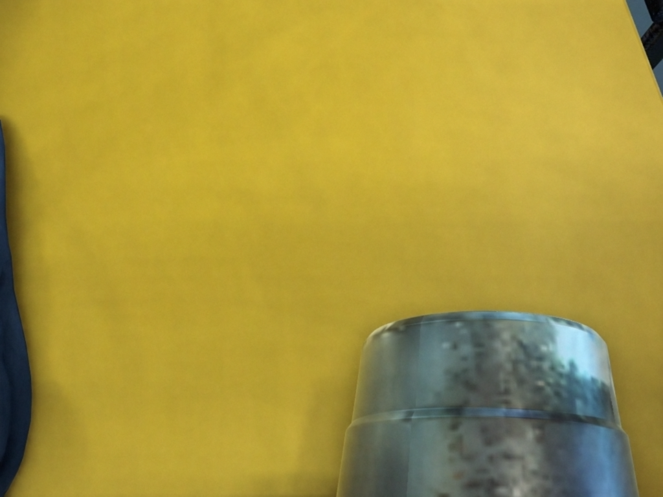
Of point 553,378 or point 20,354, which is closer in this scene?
point 553,378

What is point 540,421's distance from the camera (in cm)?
12.3

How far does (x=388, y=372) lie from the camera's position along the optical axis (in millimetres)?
137

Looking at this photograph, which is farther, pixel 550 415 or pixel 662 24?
pixel 662 24

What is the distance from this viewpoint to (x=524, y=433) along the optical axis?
4.80 inches

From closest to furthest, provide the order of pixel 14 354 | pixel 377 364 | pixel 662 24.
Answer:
pixel 377 364 < pixel 14 354 < pixel 662 24

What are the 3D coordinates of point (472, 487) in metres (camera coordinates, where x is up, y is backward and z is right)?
(-0.037, -0.119, 0.022)

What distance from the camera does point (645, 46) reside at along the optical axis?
0.34 metres

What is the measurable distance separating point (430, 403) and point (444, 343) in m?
0.01

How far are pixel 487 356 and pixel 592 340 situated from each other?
0.88 inches

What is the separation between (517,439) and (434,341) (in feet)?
0.07

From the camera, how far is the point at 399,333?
13.9cm

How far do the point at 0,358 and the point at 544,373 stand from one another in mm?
117

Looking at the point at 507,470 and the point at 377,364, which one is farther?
the point at 377,364

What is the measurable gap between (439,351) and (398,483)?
0.90 inches

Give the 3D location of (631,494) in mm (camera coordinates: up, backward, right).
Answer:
(-41, -128, 50)

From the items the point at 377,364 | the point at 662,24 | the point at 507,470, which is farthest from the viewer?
the point at 662,24

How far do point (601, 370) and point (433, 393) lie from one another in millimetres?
32

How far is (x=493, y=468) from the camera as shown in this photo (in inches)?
4.70

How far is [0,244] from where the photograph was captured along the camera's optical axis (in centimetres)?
17.9

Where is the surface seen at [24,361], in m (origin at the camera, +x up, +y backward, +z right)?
(-0.026, -0.178, -0.071)

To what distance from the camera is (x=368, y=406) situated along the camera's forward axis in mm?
139

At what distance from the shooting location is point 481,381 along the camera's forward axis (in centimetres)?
12.7
